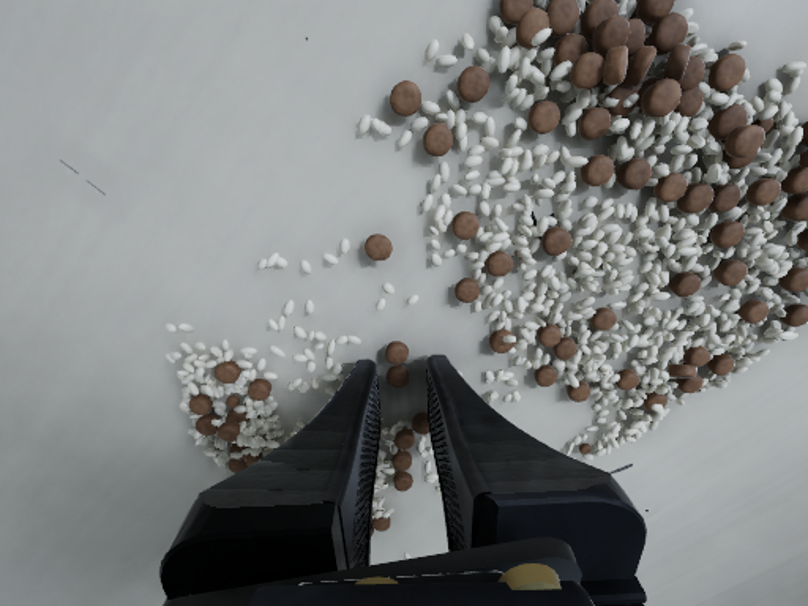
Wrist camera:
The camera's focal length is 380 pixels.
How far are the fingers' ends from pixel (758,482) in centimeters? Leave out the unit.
15.7
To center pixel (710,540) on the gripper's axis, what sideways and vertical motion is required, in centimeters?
right 13.9 and down 9.4
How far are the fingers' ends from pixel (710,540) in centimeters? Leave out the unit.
16.8
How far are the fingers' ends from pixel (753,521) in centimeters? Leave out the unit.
17.5
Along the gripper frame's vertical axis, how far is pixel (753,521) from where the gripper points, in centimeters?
down 8.2
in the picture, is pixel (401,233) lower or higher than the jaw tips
higher
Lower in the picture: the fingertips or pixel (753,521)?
pixel (753,521)
